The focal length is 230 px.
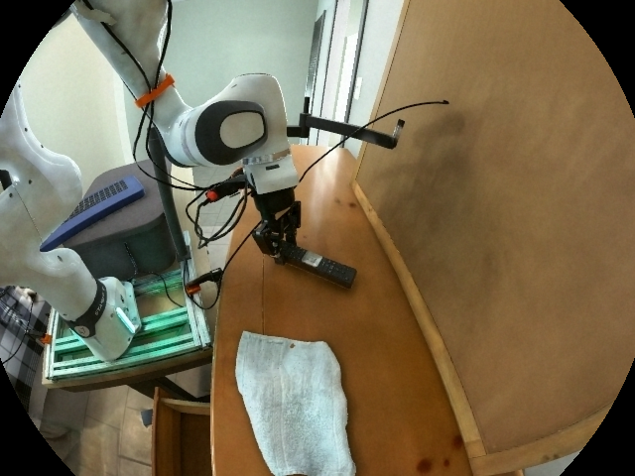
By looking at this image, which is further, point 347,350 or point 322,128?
point 322,128

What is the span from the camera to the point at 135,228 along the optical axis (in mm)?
440

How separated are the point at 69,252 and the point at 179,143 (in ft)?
0.936

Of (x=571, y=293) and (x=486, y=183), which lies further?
(x=486, y=183)

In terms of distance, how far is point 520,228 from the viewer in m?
0.225

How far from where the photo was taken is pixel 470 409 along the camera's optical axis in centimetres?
23.9

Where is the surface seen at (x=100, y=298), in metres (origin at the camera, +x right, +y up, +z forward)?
(-0.409, -0.115, 0.295)

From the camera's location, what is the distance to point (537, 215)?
0.653 feet

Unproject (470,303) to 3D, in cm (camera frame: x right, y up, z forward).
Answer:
(23.8, -10.2, 29.9)

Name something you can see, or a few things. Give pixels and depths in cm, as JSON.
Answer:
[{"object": "white towel", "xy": [306, 392], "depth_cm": 28.9}, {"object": "black remote control", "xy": [308, 260], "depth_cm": 46.8}]

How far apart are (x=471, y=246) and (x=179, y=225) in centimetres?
63.9

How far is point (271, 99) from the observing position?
0.297 m

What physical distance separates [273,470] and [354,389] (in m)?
0.176

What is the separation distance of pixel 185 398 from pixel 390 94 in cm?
116.5

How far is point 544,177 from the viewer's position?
185mm

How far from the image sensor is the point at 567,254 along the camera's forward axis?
155 mm

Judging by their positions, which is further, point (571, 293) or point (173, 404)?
point (173, 404)

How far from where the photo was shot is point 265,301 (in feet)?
1.373
